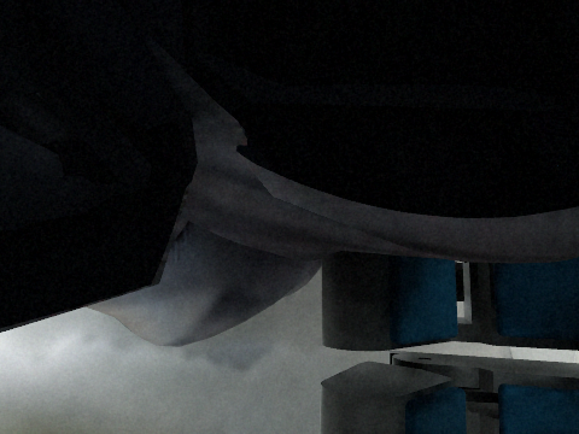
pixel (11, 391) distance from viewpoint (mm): 172
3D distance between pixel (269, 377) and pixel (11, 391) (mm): 111
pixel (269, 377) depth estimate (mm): 212
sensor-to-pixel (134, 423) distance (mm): 188
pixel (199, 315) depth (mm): 83
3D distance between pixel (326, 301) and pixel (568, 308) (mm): 48
